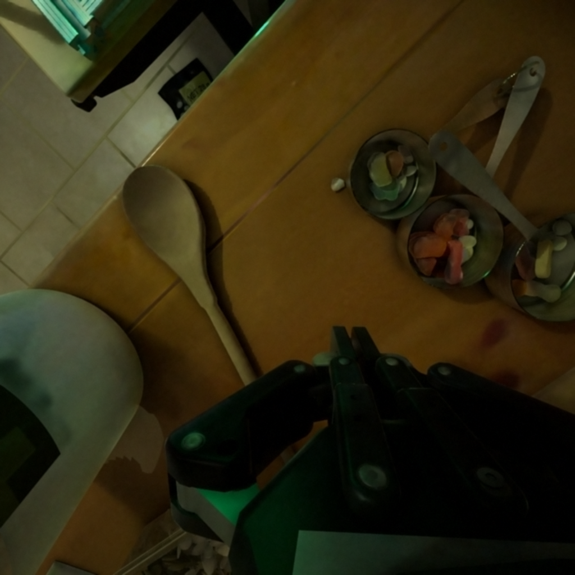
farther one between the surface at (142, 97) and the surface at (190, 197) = the surface at (142, 97)
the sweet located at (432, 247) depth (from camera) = 23.5 centimeters
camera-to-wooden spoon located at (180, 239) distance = 24.9 centimeters
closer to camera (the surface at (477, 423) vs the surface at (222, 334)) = the surface at (477, 423)
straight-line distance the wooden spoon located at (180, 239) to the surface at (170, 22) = 31.8 centimeters
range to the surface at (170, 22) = 37.9 centimeters
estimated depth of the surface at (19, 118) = 103.3 centimeters
